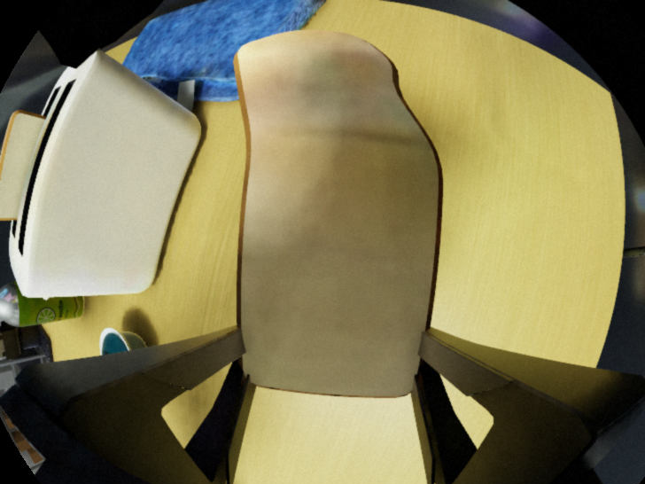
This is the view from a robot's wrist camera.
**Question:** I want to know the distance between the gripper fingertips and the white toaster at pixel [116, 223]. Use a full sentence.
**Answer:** The distance from the fingertips to the white toaster at pixel [116, 223] is 22.5 cm.

